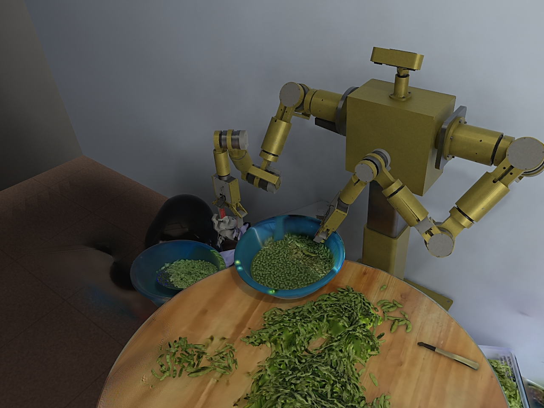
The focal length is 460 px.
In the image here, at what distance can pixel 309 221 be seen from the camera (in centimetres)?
174.7

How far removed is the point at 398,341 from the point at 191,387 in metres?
0.656

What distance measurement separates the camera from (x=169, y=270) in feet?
6.675

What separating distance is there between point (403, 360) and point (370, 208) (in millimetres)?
562

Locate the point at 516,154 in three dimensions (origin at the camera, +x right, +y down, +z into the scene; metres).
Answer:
(0.670, -0.136, 1.250)

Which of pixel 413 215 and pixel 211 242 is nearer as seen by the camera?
pixel 413 215

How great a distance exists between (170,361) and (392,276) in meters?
0.826

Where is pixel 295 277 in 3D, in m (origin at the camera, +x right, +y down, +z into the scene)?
(0.082, 0.261, 1.617)

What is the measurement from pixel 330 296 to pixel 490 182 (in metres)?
0.645

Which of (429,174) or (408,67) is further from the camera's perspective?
(429,174)

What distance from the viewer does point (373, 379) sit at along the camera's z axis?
133.4 centimetres

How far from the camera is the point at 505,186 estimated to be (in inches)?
48.93

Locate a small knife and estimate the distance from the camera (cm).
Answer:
[476, 366], 134.2 cm

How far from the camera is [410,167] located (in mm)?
1472

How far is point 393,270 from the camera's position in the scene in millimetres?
1809

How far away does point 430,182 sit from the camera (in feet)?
4.993

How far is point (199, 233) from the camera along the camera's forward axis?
8.302ft

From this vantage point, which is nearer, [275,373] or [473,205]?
[473,205]
